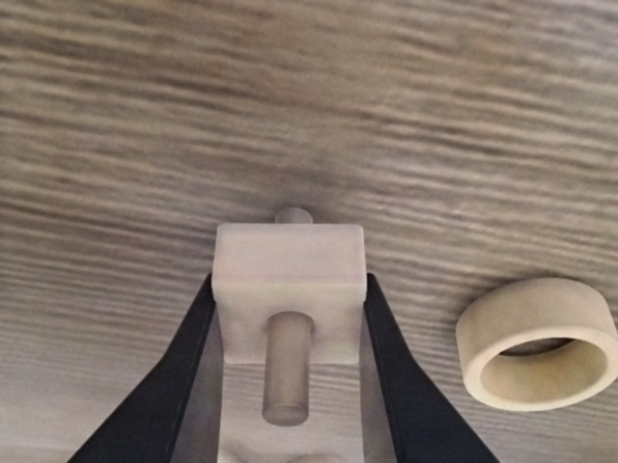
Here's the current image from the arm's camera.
Question: Checking: how far is the light square block near x=269, y=273 from my camera right now (inches)?
Answer: About 5.4 inches.

Question: Which one is more distant from the lens: the spot at x=333, y=170 or the light wooden ring near x=483, y=338?
Answer: The light wooden ring near x=483, y=338.

Question: What's the as-the-crow-flies distance from the spot at x=524, y=76 to the thin peg near x=285, y=370 (inches)?
Answer: About 2.8 inches.

Question: I'm trying to figure out if the thin peg near x=285, y=370 or the spot at x=114, y=204 is closer to the camera. Which?
Answer: The thin peg near x=285, y=370.

Question: Of the spot at x=46, y=381 and the spot at x=372, y=27, which lies nearer to the camera?
Answer: The spot at x=372, y=27.

Question: Estimate depth: the spot at x=603, y=176. Use inches.
Answer: About 6.2 inches.

